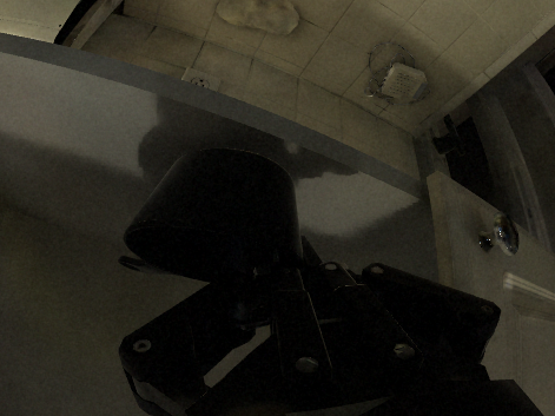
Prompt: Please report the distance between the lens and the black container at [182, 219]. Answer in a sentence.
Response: Seen from the camera, the black container at [182, 219] lies at a depth of 0.116 meters.

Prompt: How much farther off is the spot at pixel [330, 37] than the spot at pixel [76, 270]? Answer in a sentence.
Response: Behind the spot at pixel [76, 270], at a greater camera distance, sits the spot at pixel [330, 37], by 0.242 meters.

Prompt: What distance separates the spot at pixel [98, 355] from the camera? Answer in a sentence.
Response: The distance from the camera to the spot at pixel [98, 355] is 0.297 meters.

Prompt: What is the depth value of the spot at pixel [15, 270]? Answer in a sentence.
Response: The distance from the camera to the spot at pixel [15, 270] comes out to 0.285 meters.

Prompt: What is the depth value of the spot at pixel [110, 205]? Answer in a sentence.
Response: The range from the camera to the spot at pixel [110, 205] is 0.258 meters.

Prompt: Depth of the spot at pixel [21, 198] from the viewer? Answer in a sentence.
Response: From the viewpoint of this photo, the spot at pixel [21, 198] is 0.271 meters away.

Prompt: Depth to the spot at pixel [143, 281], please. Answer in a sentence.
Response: From where the picture was taken, the spot at pixel [143, 281] is about 0.359 meters away.

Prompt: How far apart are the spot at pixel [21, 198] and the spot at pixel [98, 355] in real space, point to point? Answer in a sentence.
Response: distance from the spot at pixel [21, 198] to the spot at pixel [98, 355] is roughly 0.201 meters

